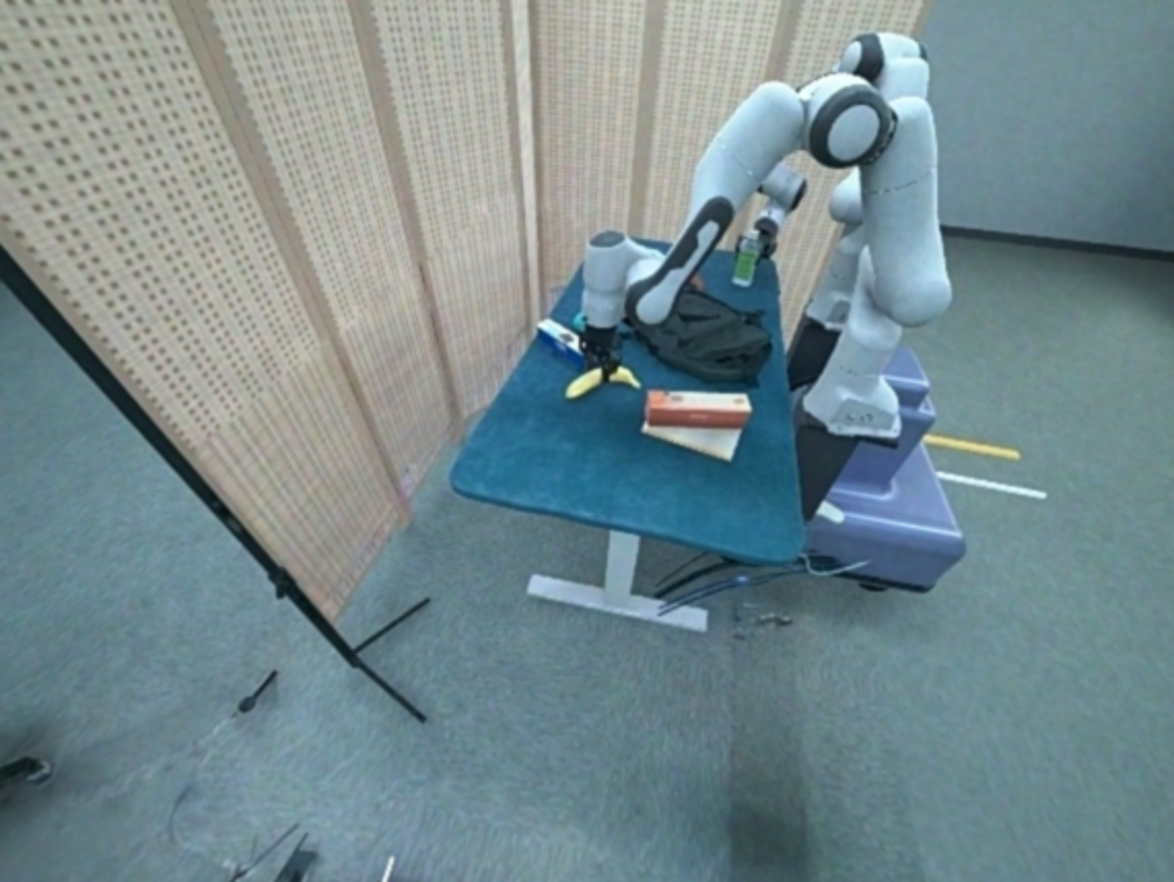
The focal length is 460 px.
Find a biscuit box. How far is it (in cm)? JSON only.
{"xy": [699, 404], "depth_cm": 101.7}
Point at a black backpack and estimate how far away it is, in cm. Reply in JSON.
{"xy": [697, 330], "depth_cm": 128.6}
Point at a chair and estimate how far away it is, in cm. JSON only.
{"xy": [21, 769], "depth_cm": 107.5}
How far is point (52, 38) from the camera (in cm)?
59.0
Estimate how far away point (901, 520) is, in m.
1.345
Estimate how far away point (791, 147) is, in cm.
75.6
